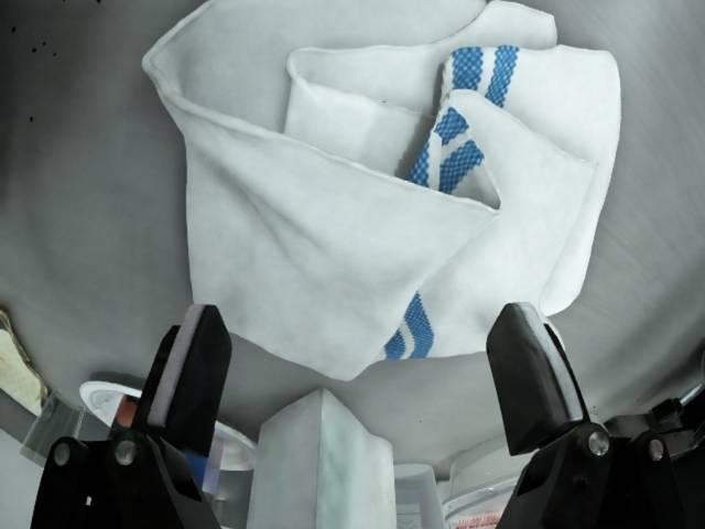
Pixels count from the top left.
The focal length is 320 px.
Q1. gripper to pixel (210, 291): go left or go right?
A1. left

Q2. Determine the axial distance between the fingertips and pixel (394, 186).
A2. 0.2 inches.

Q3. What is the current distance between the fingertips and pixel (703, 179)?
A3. It measures 9.0 inches.

